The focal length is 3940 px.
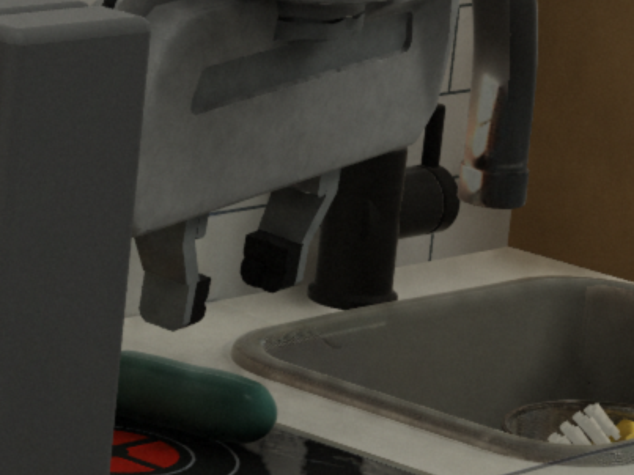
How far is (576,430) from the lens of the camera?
1.559 meters

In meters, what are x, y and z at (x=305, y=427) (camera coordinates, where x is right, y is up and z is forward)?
(-0.004, -0.068, 1.415)

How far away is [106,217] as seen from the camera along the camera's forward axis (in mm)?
870

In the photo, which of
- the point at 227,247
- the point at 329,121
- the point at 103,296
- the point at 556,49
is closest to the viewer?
the point at 103,296

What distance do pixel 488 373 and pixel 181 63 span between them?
0.408 m

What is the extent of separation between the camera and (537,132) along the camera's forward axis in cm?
170.7

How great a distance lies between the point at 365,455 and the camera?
137.2 cm

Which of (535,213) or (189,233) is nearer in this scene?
(189,233)

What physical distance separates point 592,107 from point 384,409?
290mm

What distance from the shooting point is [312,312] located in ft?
5.174

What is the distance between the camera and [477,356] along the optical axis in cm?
161.9

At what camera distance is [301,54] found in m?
1.324

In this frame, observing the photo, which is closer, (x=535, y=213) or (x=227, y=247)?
(x=227, y=247)

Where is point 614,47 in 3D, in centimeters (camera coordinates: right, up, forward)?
(12.6, 8.1, 167.5)

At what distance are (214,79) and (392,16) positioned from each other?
11.5 cm

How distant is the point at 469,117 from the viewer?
4.811ft

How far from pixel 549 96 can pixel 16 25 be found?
875mm

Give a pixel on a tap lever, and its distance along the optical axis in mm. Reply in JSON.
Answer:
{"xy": [430, 145], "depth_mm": 1616}
